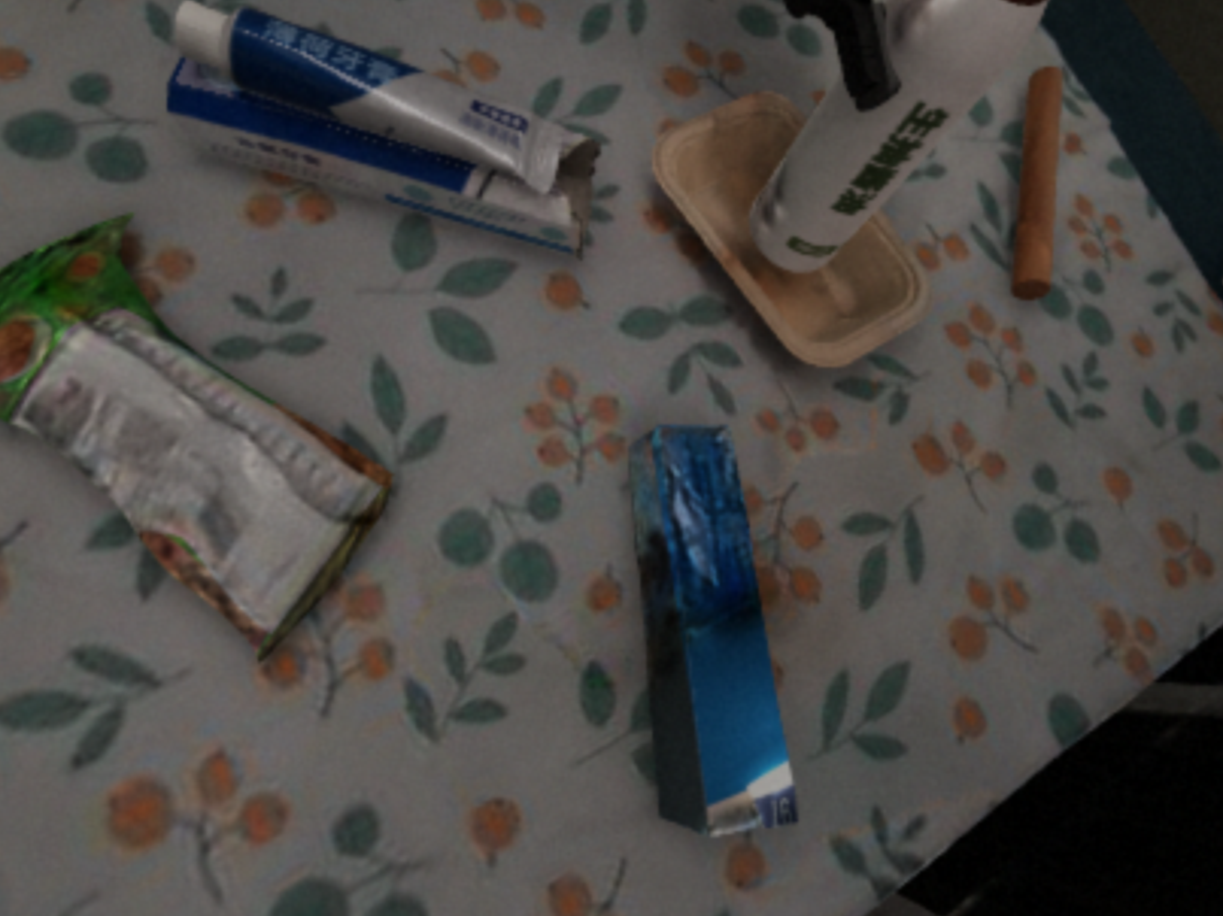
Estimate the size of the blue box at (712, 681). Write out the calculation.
Real size ≈ 20.2 cm
Edges: (680, 425), (731, 833)
Apparent size = √((731 − 680)² + (833 − 425)²) = 411 px
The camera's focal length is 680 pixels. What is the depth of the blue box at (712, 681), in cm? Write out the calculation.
Depth = focal length × real size ÷ apparent size = 680 × 20.2 ÷ 411 = 33.4 cm
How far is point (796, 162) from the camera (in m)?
0.369
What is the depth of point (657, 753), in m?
0.359
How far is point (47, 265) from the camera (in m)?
0.337
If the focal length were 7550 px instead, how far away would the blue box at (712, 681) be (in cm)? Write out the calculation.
Depth = focal length × real size ÷ apparent size = 7550 × 20.2 ÷ 411 = 371.1 cm
